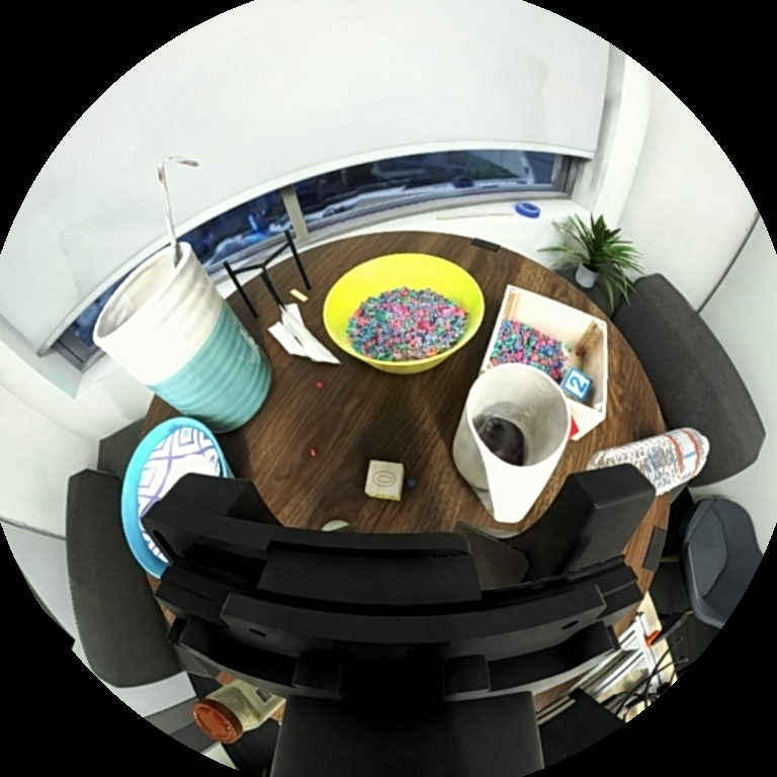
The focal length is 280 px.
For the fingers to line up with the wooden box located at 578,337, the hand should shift 220 mm to the right.
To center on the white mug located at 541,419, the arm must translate right.
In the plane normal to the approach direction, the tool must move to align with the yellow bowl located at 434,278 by 37 mm to the right and 131 mm up.
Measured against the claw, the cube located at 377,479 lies left.
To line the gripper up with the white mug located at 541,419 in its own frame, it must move 22 mm up.
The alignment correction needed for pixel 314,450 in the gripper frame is 95 mm to the left and 41 mm down.
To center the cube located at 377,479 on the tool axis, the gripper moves 24 mm to the left and 36 mm down.
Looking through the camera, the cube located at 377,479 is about 240 mm away.
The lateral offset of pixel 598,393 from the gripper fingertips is 196 mm to the right.
